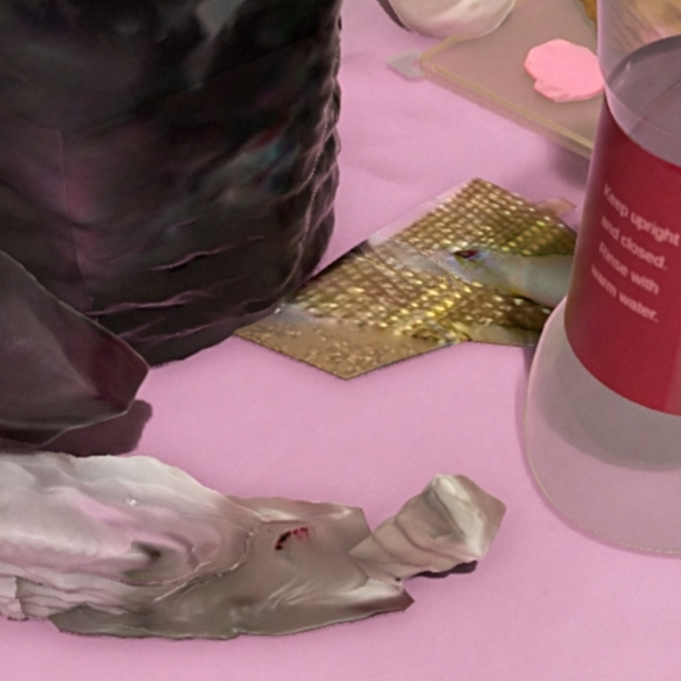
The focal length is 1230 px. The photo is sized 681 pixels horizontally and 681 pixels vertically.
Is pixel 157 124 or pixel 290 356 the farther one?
pixel 290 356

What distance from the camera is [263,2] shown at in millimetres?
373

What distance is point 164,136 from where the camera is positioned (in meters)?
0.38

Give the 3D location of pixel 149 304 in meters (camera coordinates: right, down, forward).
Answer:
(-0.066, -0.013, 0.431)

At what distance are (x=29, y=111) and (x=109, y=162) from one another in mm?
28

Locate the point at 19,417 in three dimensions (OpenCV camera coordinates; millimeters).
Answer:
(-98, 23, 387)

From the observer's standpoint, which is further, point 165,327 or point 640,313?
point 165,327

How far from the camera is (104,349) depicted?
38.2 centimetres

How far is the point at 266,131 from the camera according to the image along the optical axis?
411mm

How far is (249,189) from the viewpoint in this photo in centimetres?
42.5

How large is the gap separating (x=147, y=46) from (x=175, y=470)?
0.478 ft

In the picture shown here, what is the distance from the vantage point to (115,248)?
39.8cm

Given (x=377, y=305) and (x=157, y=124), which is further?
(x=377, y=305)

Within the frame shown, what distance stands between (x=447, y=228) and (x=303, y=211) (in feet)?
0.27

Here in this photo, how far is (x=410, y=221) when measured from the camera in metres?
0.52

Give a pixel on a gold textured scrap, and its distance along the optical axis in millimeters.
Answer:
[383, 303], 480 millimeters

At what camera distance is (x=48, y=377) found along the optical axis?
1.180 ft

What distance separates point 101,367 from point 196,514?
0.06m
